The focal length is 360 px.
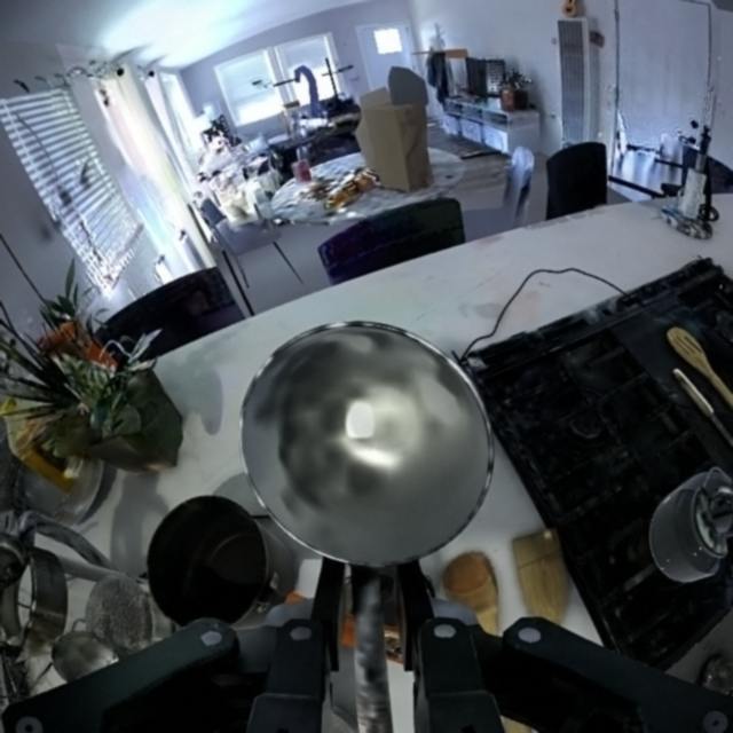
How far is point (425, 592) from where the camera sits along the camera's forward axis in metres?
0.081

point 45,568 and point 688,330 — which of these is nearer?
point 45,568

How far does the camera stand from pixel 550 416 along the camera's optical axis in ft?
1.610

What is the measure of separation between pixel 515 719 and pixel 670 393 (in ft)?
1.875

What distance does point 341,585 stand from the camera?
0.284ft

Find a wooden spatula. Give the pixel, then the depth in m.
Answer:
(544, 601), 0.316 m

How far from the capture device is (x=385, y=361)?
11.9 centimetres

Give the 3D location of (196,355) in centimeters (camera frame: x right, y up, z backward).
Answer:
(-38.3, 2.5, -74.4)

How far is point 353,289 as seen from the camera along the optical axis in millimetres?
770

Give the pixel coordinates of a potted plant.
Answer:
(134, 428)

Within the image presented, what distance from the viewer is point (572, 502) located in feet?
1.337

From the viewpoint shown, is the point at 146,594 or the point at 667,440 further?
the point at 667,440

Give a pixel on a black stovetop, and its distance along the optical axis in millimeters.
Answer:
(511, 433), 458 millimeters

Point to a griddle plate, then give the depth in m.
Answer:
[636,338], 0.493 m

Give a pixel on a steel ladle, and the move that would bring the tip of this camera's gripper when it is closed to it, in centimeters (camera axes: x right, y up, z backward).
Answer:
(355,409), offset (-0.5, 5.5, -1.8)

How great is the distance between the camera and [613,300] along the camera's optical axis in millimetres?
549

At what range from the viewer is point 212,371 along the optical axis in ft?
2.284

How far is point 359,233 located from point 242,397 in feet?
1.751

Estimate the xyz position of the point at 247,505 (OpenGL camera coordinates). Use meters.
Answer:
(-0.177, -0.208, -0.487)

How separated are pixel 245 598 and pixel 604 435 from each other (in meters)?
0.562

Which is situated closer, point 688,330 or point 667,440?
point 667,440

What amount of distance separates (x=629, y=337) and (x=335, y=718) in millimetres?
688
